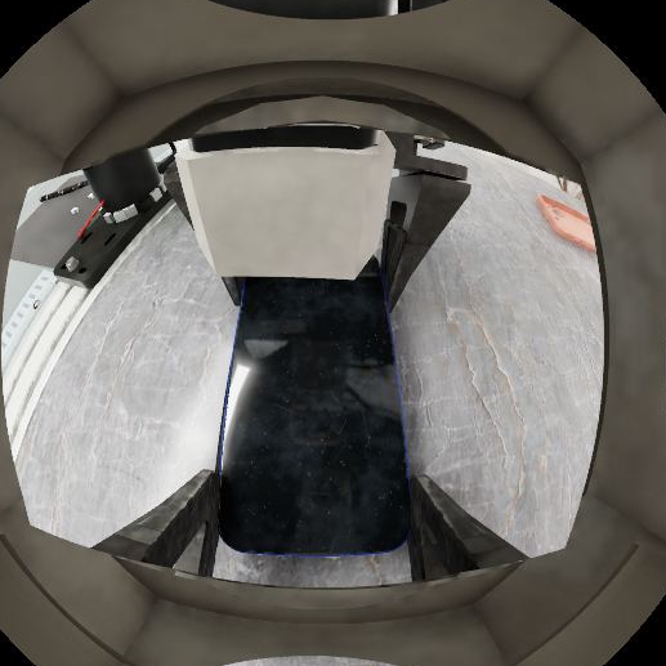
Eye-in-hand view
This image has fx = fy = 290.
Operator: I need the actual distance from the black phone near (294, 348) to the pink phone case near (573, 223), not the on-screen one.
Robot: 36.7 cm
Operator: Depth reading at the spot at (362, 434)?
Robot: 10.3 cm
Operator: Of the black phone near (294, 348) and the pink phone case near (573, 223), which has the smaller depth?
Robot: the black phone
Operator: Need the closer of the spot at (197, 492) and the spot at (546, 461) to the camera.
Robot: the spot at (197, 492)
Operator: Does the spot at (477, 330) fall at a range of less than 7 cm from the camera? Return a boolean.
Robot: false
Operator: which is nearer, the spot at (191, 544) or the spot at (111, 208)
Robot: the spot at (191, 544)
